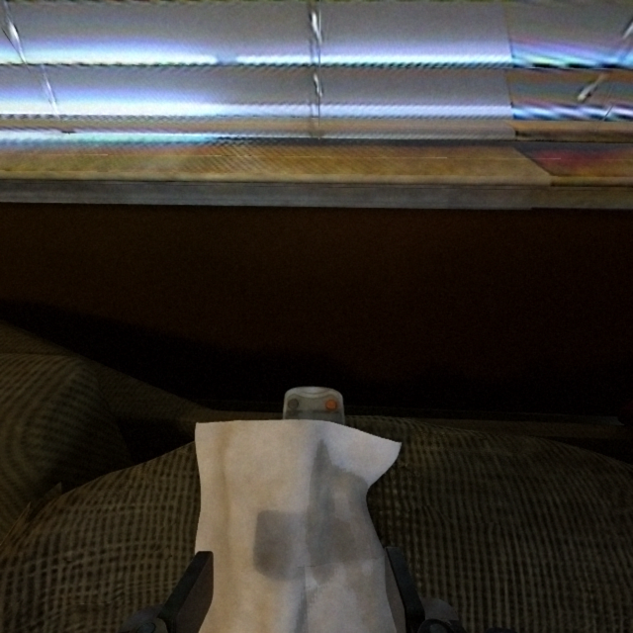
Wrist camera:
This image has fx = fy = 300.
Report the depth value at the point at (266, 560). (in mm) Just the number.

159

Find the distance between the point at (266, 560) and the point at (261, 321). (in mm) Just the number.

493

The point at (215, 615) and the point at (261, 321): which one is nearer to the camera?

point at (215, 615)

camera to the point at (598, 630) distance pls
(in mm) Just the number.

169

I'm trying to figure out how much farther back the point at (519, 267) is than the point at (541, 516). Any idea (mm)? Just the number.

277

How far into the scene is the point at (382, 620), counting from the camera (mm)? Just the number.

168

